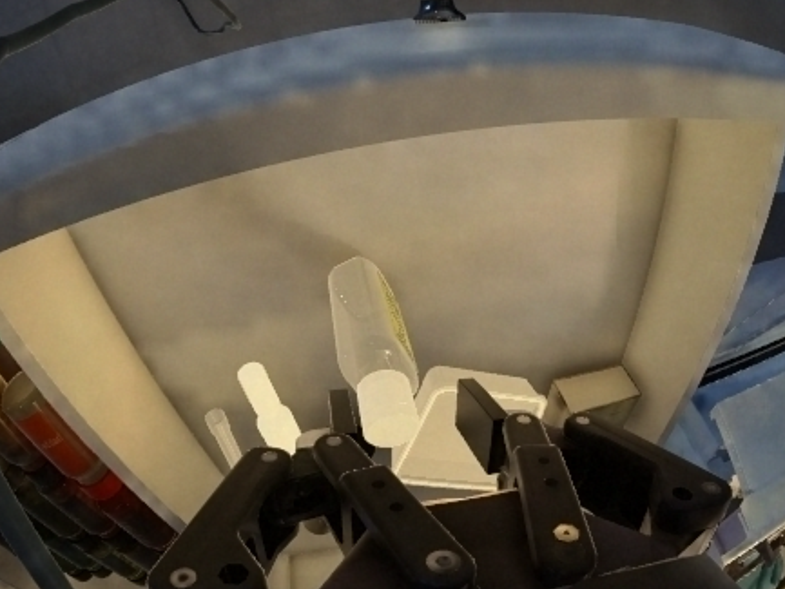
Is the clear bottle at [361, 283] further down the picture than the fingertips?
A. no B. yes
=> A.
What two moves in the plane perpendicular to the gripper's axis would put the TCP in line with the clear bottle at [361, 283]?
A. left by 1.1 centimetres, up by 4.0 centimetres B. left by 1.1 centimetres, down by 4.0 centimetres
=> A.
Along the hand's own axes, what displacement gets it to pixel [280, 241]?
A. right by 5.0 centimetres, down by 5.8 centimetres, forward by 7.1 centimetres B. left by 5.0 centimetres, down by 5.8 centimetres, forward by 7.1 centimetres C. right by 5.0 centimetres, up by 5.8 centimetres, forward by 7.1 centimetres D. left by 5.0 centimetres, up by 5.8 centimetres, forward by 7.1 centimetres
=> D.
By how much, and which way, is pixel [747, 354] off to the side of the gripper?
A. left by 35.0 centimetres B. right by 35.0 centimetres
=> B.
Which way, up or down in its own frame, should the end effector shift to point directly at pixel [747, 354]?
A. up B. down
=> B.
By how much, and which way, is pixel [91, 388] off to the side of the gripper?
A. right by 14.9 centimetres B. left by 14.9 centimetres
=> B.
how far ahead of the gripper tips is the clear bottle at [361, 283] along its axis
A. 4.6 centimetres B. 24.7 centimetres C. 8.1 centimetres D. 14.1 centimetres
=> A.
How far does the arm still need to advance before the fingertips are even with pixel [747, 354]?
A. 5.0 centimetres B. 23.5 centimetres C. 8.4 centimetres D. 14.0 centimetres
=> C.
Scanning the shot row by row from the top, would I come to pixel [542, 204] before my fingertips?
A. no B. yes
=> B.
